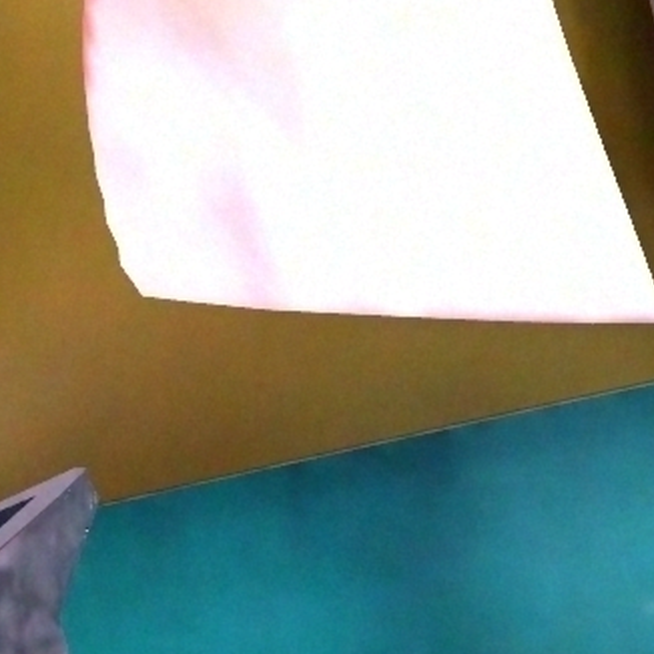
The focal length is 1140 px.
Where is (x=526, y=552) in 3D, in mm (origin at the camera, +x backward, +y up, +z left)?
(-320, -64, -57)

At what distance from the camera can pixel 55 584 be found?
4.44 inches

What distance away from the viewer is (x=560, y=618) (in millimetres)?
315

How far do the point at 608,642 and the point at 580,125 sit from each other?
0.475 feet

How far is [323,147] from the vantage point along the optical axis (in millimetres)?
273

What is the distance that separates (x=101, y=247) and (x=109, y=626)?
118 mm

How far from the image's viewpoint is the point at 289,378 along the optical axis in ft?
0.869

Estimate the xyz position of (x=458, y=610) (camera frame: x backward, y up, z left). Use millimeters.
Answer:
(-319, -80, -37)

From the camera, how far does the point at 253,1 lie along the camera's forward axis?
0.283m

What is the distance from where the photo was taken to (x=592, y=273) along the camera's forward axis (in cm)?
25.9

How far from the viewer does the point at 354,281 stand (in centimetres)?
26.6

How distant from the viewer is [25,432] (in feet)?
0.887

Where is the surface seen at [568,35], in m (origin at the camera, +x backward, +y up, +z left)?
(-0.273, 0.071, -0.059)

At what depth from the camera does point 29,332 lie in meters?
0.275
